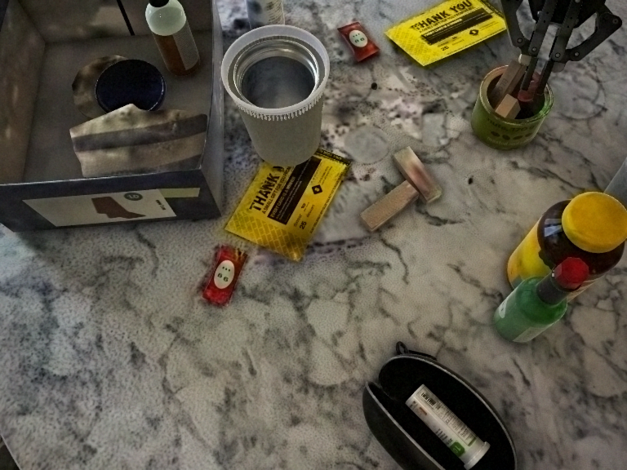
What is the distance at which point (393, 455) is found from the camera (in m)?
0.526

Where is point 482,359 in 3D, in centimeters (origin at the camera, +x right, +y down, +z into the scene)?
(18.5, 13.7, 61.5)

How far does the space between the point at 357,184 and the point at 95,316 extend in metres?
0.353

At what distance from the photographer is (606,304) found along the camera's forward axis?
0.632 m

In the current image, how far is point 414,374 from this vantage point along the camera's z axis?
1.977 feet

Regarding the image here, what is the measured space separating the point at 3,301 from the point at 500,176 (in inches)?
24.55

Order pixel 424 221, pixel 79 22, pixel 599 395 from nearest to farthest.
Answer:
1. pixel 599 395
2. pixel 424 221
3. pixel 79 22

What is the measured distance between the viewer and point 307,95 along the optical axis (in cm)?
67.8

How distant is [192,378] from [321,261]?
7.79 inches

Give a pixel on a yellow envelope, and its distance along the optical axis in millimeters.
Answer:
(284,219), 690 millimeters

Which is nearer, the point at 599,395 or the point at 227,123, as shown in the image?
the point at 599,395

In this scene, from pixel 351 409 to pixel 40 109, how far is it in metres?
0.578

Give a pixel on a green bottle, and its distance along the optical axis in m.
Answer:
[519, 326], 0.565 m

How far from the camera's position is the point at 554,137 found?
721 millimetres

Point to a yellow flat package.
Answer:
(434, 24)

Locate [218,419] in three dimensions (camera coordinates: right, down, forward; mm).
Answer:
(-102, 199, 602)

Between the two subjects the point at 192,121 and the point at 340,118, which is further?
the point at 340,118

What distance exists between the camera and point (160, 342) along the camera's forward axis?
0.639 meters

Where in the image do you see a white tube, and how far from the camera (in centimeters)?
(437, 422), 56.1 centimeters

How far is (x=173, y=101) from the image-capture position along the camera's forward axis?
0.768 m

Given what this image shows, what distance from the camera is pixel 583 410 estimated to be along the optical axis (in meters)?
0.589
